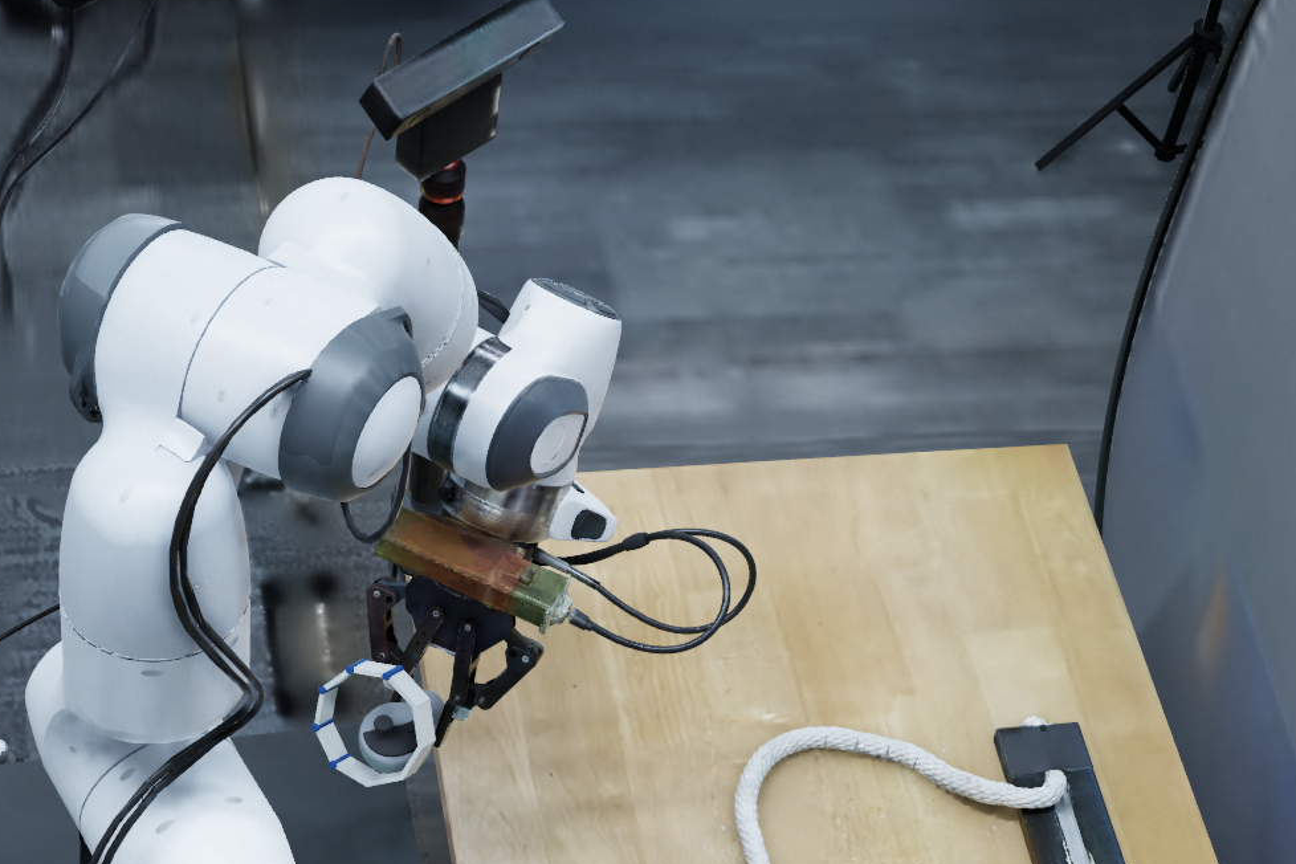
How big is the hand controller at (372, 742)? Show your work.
True span: about 9.1 cm
Opposite edges: (365, 785), (387, 663)
Span in pixels = sqrt((387 - 365)^2 + (785 - 663)^2) = 124 px
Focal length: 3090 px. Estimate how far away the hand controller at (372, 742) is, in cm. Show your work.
Distance = focal length * true span / span in pixels = 3090 * 9.1 / 124 = 226.8 cm
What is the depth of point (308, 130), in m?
4.11
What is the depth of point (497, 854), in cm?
240.0
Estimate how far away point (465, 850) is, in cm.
240.1
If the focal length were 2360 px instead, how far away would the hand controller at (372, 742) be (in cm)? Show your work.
Distance = focal length * true span / span in pixels = 2360 * 9.1 / 124 = 173.2 cm
